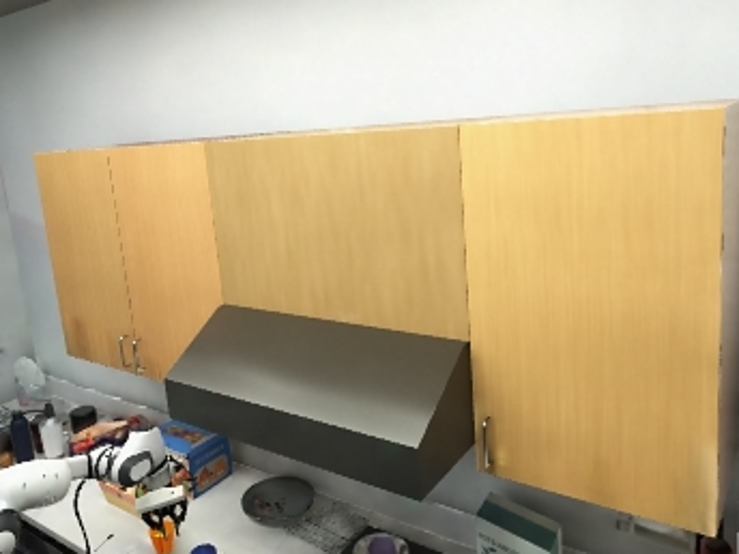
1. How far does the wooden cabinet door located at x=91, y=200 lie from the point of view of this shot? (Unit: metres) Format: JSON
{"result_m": 2.07}
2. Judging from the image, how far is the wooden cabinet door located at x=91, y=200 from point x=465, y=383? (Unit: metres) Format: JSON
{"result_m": 1.38}
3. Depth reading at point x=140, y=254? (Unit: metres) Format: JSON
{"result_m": 1.99}
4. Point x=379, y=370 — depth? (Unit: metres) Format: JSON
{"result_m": 1.44}
